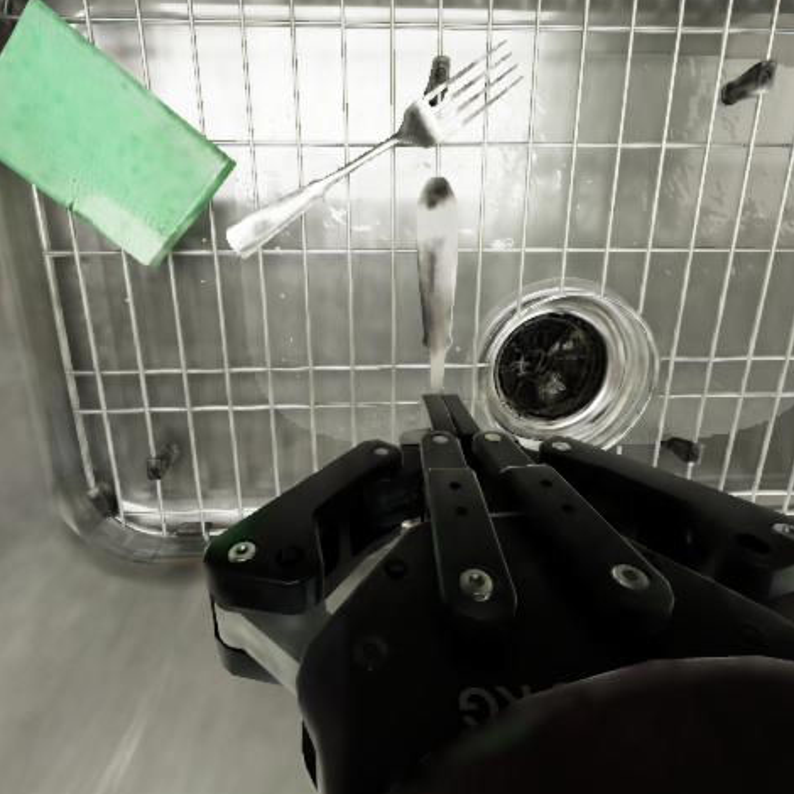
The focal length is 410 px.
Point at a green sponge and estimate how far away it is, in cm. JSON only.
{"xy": [154, 190], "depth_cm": 22.2}
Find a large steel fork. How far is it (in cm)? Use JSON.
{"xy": [441, 249], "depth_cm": 16.9}
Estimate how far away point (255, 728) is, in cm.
18.7
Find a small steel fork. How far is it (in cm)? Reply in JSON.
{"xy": [418, 119], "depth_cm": 23.2}
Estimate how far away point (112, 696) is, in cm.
20.1
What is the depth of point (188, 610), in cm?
24.6
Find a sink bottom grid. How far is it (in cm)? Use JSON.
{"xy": [671, 237], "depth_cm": 27.6}
